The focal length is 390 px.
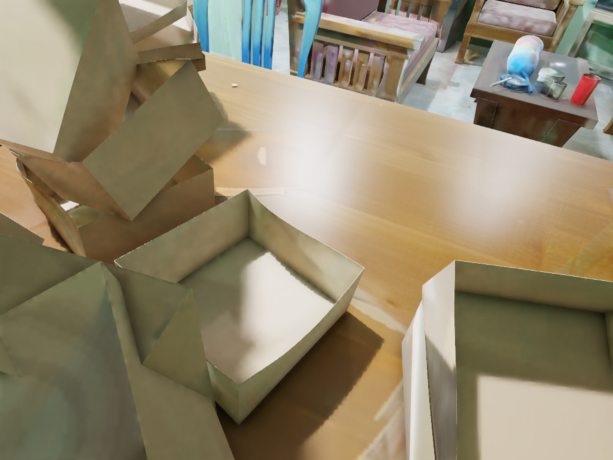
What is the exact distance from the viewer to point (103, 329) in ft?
0.55

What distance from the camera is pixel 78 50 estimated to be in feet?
0.98

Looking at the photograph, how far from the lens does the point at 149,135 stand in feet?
1.19

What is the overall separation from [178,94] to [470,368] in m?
0.35

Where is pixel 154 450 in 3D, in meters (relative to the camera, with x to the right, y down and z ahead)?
(-0.055, 0.079, 0.141)

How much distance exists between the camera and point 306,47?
1.32 metres

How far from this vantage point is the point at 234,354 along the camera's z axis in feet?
1.14

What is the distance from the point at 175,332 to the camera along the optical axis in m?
0.20

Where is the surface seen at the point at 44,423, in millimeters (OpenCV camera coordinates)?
(-100, 74, 150)

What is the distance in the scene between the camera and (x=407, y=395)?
32.0 cm

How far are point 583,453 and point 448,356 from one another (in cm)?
14.1

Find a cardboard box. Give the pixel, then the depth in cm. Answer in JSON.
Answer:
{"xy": [418, 398], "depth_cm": 28.7}

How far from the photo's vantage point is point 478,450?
0.921 ft

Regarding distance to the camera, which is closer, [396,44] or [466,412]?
[466,412]

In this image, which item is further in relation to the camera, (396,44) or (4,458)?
(396,44)

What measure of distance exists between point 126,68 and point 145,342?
33.5 cm

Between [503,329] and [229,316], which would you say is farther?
[229,316]

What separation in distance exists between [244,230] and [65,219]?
17.5cm
